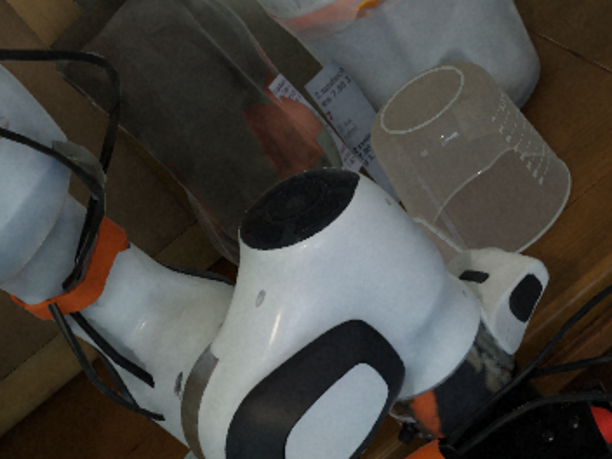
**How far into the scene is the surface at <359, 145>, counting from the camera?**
roughly 110.1 cm

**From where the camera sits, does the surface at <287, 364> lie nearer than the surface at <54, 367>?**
yes

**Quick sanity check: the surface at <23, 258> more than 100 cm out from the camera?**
no

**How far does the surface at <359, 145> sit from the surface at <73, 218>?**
roughly 44.3 cm

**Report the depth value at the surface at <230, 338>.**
roughly 68.5 cm

